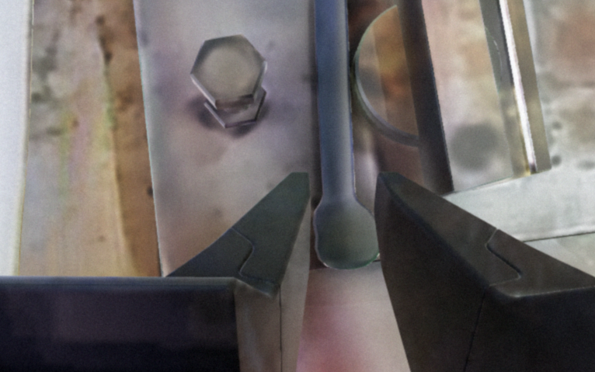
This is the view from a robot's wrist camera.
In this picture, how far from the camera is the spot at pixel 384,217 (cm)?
9.7 cm.
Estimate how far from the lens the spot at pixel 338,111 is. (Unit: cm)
13.2 cm.
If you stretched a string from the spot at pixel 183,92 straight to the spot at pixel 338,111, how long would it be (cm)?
4.3 cm.
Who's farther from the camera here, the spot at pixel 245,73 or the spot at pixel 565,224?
The spot at pixel 565,224.
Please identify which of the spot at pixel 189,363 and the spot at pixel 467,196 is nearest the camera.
The spot at pixel 189,363.
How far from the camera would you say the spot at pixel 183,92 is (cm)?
13.6 cm.
